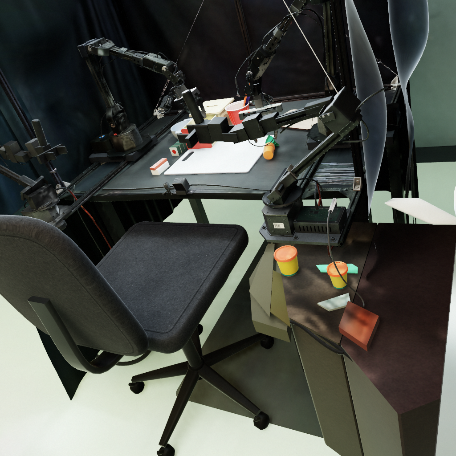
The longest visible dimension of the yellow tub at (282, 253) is 0.088 m.
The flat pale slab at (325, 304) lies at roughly 1.123 m from the camera.
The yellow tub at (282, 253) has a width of 0.058 m.
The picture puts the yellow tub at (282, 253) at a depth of 1.249 m.
